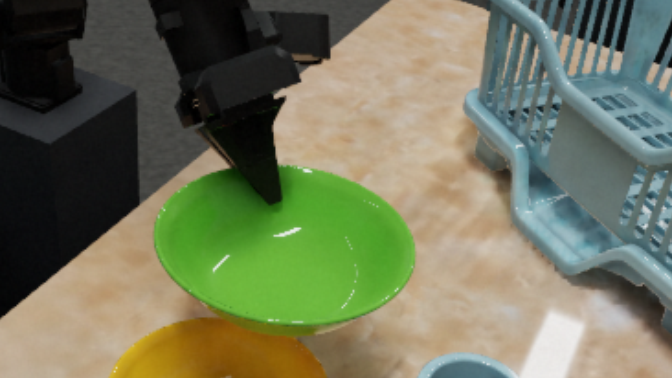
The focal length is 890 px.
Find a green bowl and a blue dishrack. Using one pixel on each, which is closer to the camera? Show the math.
Green bowl: at (364, 244), depth ≈ 65.0 cm
Blue dishrack: at (639, 204), depth ≈ 77.8 cm
Compare the depths: 65.0 < 77.8
Closer: green bowl
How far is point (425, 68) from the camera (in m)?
1.136
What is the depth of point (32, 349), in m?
0.655
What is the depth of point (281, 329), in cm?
55.2
